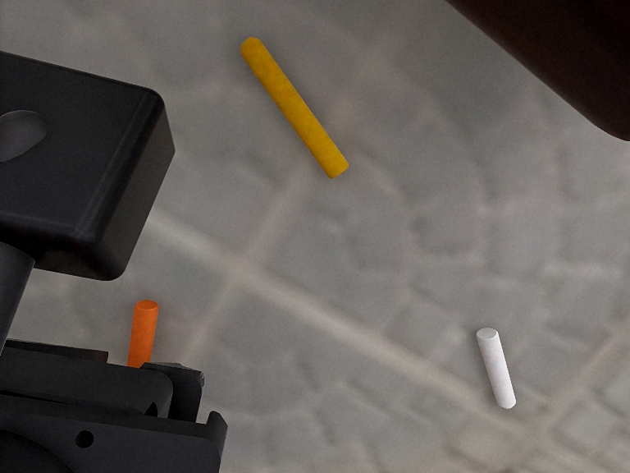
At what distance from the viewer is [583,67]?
95mm

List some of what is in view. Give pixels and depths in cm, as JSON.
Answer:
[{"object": "yellow chalk stick", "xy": [285, 94], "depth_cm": 14.7}, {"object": "orange chalk stick", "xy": [145, 343], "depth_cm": 17.2}, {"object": "white chalk stick", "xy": [504, 387], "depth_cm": 19.2}]

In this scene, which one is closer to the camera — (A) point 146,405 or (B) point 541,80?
(A) point 146,405

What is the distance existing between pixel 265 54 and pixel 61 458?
0.147m

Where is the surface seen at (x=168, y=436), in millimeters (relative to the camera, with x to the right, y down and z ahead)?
(-34, 46, 80)

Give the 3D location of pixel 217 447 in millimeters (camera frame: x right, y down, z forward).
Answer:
(-23, 50, 82)

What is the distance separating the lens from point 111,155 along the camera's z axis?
6.8cm

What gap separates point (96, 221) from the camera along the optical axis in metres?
0.063

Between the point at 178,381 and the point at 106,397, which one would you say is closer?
the point at 106,397

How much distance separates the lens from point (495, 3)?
0.306 ft

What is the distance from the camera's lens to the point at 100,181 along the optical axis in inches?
2.56

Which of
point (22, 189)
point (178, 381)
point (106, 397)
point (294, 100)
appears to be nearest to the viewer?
point (22, 189)

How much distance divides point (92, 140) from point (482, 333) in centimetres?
19.6

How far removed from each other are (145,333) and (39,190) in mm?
127

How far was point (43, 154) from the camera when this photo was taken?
0.065 metres

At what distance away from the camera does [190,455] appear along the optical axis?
0.080m

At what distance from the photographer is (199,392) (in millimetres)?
109
